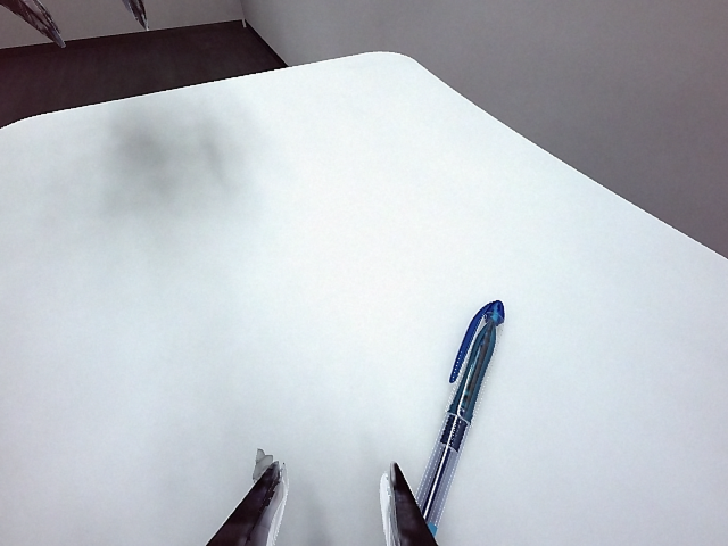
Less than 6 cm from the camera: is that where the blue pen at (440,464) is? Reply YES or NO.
NO

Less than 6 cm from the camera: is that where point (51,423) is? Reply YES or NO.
NO

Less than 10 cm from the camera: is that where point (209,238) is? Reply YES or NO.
NO

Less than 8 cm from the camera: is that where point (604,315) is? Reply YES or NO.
NO

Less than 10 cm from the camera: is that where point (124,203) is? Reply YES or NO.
NO

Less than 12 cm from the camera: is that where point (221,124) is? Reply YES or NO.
NO

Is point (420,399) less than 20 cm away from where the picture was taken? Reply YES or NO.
YES

